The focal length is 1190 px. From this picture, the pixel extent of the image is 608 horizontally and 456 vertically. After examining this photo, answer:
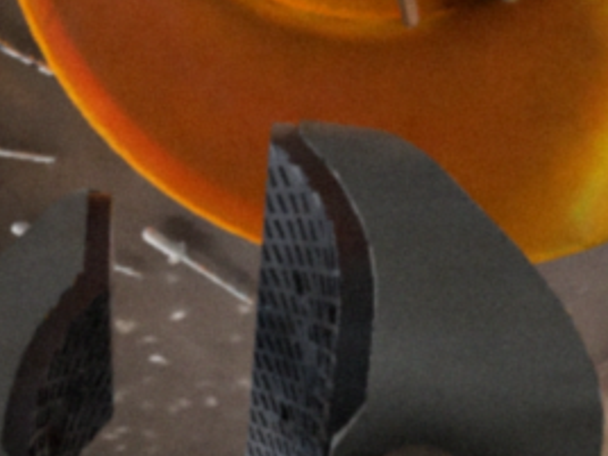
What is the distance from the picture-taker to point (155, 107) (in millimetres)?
186

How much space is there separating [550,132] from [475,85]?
0.081 ft

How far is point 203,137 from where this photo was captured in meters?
0.191

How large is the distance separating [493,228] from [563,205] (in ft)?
0.334

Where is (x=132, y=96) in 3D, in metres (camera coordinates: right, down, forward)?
(-0.026, -0.020, 0.182)

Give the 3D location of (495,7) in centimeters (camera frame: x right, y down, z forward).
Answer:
(3.8, -4.4, 24.8)

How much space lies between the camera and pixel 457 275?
0.293 feet

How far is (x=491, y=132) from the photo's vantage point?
8.36 inches

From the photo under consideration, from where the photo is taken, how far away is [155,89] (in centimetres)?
18.9

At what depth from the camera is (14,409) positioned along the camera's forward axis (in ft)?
0.326

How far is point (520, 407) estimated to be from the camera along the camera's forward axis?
0.289 feet

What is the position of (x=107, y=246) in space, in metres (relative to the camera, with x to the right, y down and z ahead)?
(-0.019, 0.002, 0.114)

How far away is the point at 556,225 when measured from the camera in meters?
0.188

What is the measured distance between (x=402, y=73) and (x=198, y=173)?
6.6cm

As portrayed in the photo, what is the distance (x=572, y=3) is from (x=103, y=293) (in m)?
0.149

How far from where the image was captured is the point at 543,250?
185 mm
